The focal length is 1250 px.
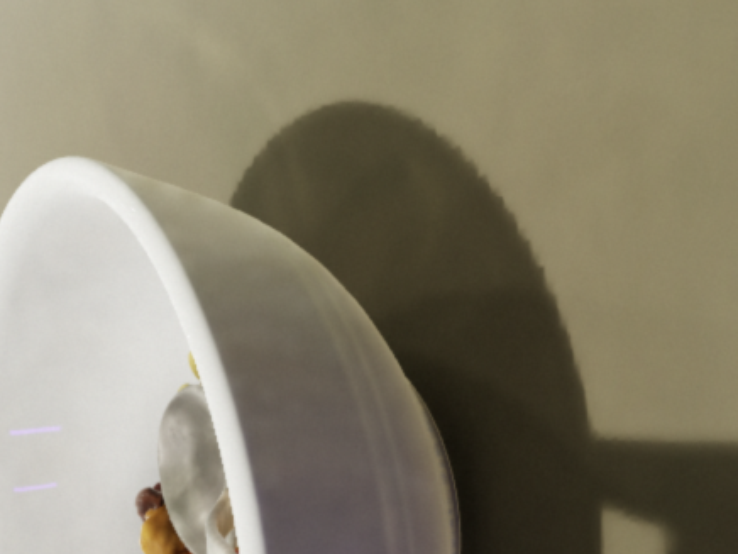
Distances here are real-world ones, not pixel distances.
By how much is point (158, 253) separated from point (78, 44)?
24.7cm

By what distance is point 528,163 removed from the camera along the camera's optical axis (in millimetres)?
241

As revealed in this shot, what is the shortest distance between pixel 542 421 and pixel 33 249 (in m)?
0.12

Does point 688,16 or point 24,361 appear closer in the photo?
point 688,16

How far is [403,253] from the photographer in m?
0.28

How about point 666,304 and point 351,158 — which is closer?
point 666,304

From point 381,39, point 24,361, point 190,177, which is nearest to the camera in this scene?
point 381,39

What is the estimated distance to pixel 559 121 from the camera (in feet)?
0.77

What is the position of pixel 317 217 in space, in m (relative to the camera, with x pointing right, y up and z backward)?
(-0.013, 0.015, -0.308)

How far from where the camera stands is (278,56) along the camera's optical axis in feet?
1.04

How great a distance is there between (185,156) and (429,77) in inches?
4.84

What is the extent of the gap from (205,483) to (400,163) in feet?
0.30

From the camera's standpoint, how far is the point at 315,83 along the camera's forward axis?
304 mm

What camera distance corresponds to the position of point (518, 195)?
0.24 m

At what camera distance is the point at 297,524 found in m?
0.20

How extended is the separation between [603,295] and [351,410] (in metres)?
0.05

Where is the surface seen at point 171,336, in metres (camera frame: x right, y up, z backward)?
(-0.051, -0.015, -0.319)

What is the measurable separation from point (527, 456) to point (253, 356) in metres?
0.07

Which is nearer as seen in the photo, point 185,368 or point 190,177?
point 185,368

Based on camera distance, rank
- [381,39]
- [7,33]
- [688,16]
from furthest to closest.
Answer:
[7,33]
[381,39]
[688,16]

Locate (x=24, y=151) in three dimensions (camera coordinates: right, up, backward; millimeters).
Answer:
(-137, 50, -492)

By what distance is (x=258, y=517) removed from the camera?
19.0 cm

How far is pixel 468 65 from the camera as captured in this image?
0.25 m
